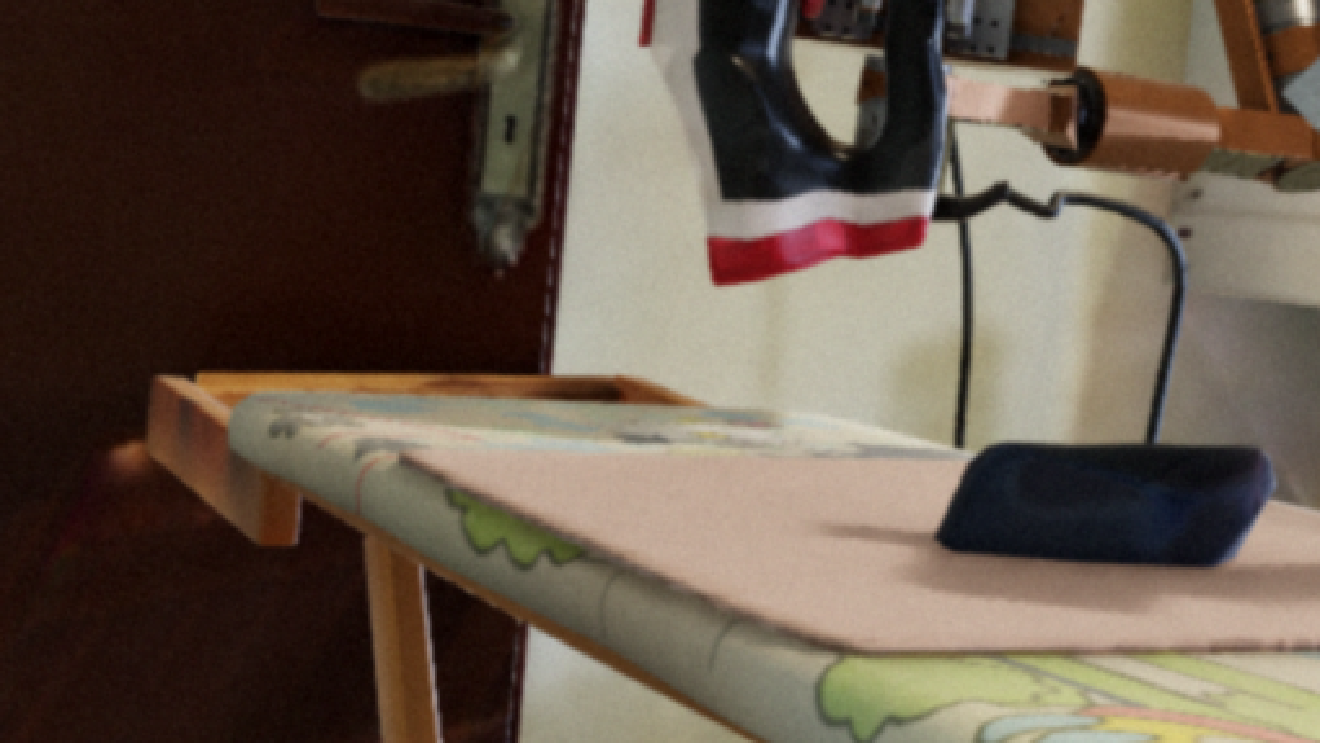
### What is the direct line distance between the pink cloth located at 832,568 and the steam iron cord located at 1178,291? Tell me briefly.
Close to 44 cm.

### Along its longest axis, how long is the small dark navy cloth located at 1031,480? Tell me briefly.
Roughly 11 cm.

### Could you check which is nearer to the camera, the steam iron cord located at 1178,291 or the pink cloth located at 832,568? Tell me briefly.
Should be the pink cloth.

### Tell me the distance from the camera to the small dark navy cloth located at 1031,480. Tell me briefly.
81 cm or so.

